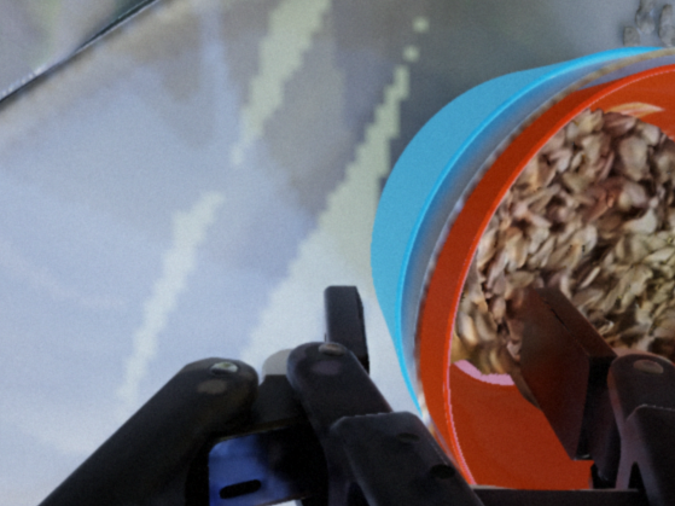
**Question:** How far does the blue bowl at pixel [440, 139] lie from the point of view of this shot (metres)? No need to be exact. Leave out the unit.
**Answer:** 0.19

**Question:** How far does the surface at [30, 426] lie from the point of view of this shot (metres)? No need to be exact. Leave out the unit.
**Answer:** 0.21

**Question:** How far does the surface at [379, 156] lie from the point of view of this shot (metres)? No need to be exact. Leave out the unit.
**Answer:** 0.22

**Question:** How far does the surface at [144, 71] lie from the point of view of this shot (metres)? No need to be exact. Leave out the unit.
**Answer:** 0.19

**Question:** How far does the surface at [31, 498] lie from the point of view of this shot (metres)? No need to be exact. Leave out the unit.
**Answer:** 0.22

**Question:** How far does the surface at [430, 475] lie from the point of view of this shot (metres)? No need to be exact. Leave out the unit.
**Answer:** 0.09

